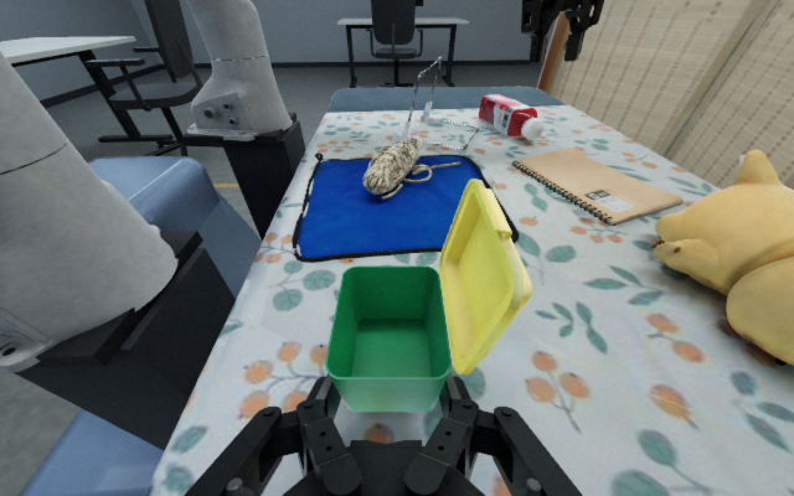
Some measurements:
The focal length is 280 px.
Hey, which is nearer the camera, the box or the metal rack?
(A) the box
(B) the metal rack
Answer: (A) the box
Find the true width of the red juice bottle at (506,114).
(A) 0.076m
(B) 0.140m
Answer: (A) 0.076m
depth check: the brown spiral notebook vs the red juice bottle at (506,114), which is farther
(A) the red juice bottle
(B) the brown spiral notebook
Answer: (A) the red juice bottle
